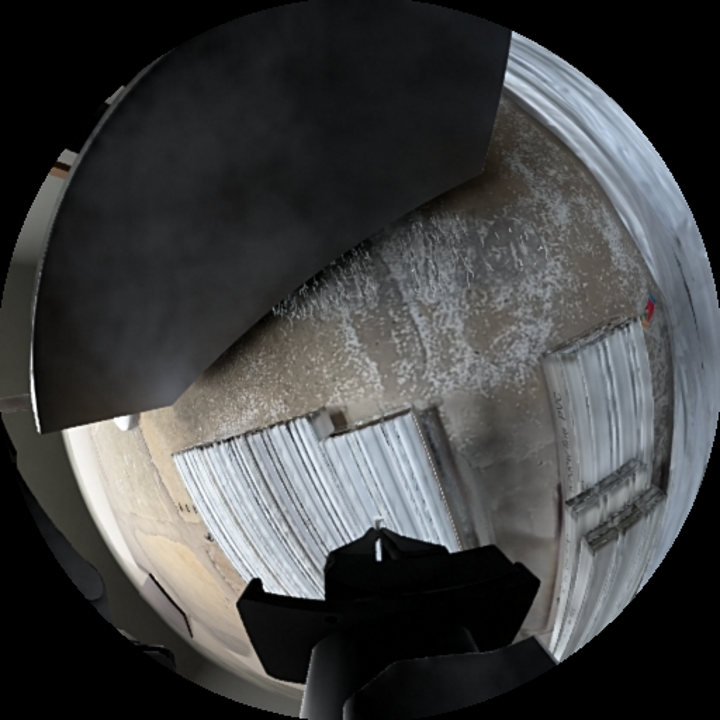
The estimated depth of point (305, 113) from the camera is 70 mm.
Point (328, 533) appears at a camera distance of 232 mm.
Measured point to point, point (584, 331) and point (317, 509) are 352 mm apart.
